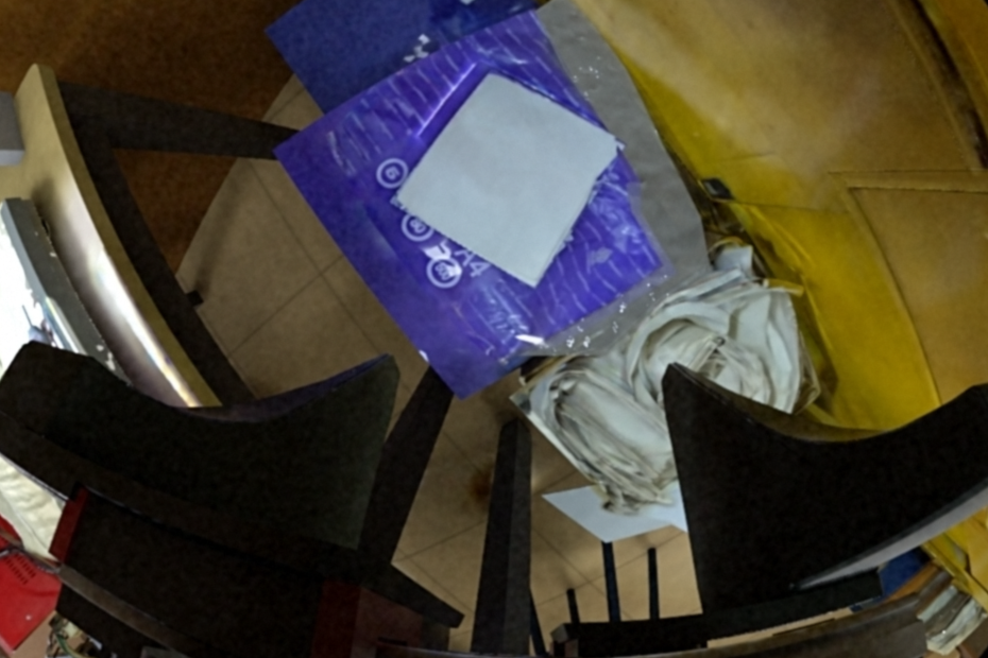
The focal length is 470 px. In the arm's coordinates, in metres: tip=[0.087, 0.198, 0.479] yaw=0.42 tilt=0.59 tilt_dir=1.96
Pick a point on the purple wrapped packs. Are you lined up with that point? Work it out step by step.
Purple wrapped packs: pixel (601, 278)
Going straight down, the gripper lands at: (532, 234)
Offset right in the picture ~ 0.085 m
Offset up in the picture ~ -0.051 m
Picture right, in the arm's axes = (cos(yaw), sin(yaw)) = (cos(0.42), sin(0.42)) = (0.913, 0.408)
Picture up, in the arm's axes = (-sin(yaw), cos(yaw)) = (-0.408, 0.913)
Move = offset right * picture right + offset up * picture up = 0.085 * (0.913, 0.408) + (-0.051) * (-0.408, 0.913) = (0.098, -0.012) m
Goal = tip + move = (0.087, 0.198) + (0.098, -0.012) = (0.185, 0.186) m
Distance to move = sqrt(0.098**2 + (-0.012)**2) = 0.099 m
Lined up (within 0.02 m)? 0.099 >= 0.02, so no
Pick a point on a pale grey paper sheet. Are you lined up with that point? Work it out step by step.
Pale grey paper sheet: pixel (498, 177)
Going straight down, the gripper lands at: (532, 234)
Offset right in the picture ~ -0.041 m
Offset up in the picture ~ 0.065 m
Picture right, in the arm's axes = (cos(yaw), sin(yaw)) = (cos(0.42), sin(0.42)) = (0.913, 0.408)
Picture up, in the arm's axes = (-sin(yaw), cos(yaw)) = (-0.408, 0.913)
Move = offset right * picture right + offset up * picture up = -0.041 * (0.913, 0.408) + 0.065 * (-0.408, 0.913) = (-0.064, 0.043) m
Goal = tip + move = (0.087, 0.198) + (-0.064, 0.043) = (0.023, 0.241) m
Distance to move = sqrt((-0.064)**2 + 0.043**2) = 0.077 m
Lined up (within 0.02 m)? 0.077 >= 0.02, so no
